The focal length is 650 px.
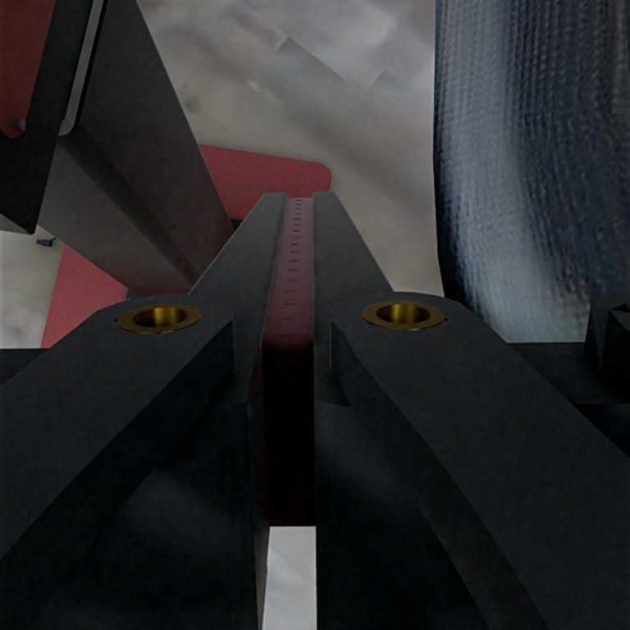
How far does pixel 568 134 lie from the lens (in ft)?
0.332

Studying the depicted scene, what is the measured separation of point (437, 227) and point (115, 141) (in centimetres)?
47.1

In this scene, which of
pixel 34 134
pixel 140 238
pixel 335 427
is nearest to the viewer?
pixel 335 427

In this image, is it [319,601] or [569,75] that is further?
[569,75]

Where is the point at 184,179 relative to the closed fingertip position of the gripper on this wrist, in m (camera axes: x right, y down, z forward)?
(-0.150, -0.148, 0.638)

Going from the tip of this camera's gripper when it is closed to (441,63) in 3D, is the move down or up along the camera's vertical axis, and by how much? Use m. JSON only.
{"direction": "up", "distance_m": 0.034}

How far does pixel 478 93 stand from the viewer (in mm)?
113

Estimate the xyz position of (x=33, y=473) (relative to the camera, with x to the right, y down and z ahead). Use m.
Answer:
(-0.013, 0.007, 0.029)

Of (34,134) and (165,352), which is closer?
(165,352)

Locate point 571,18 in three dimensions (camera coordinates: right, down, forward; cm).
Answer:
(4.2, -4.9, 10.6)

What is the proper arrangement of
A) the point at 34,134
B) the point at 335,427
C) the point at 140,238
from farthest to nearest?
1. the point at 140,238
2. the point at 34,134
3. the point at 335,427

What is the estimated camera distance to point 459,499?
0.091 feet

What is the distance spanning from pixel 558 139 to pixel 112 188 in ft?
1.671

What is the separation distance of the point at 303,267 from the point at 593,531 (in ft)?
0.187

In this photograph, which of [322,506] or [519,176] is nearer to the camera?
[322,506]

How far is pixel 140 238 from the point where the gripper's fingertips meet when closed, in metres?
0.614

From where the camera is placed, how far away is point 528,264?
10.0 cm

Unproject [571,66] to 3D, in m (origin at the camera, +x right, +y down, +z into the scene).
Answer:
(0.041, -0.040, 0.104)

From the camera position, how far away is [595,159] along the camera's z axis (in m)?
0.099

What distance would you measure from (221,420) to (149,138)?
0.612 m

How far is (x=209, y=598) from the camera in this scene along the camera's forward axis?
50 mm

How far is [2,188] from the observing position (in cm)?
36.3

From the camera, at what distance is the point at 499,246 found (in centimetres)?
10.4

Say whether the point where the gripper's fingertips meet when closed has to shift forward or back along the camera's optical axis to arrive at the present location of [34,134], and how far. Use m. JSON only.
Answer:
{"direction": "forward", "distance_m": 0.265}

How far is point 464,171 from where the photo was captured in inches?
4.36

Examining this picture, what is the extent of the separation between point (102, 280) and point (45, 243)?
0.441 feet
